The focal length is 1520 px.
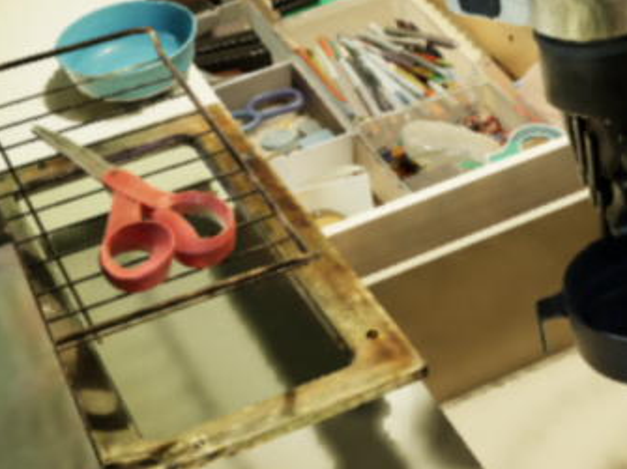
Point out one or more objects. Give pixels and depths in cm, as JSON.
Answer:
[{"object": "red scissors", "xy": [133, 198], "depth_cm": 91.5}, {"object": "wire rack", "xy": [233, 281], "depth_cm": 83.3}]

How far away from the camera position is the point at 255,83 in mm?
1588

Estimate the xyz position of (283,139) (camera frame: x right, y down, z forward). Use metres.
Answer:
(-0.029, -0.096, 1.547)

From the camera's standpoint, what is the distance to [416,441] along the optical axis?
0.931 m

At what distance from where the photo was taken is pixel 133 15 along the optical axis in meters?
1.342

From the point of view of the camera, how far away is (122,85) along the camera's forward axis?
1.258 meters

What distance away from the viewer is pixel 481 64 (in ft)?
5.262

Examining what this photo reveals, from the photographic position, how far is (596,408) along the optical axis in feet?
4.065

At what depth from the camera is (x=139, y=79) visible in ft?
4.120

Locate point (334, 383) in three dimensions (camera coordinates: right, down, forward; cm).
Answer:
(1.2, 8.7, 88.5)

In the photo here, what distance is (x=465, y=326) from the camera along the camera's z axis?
48.66 inches
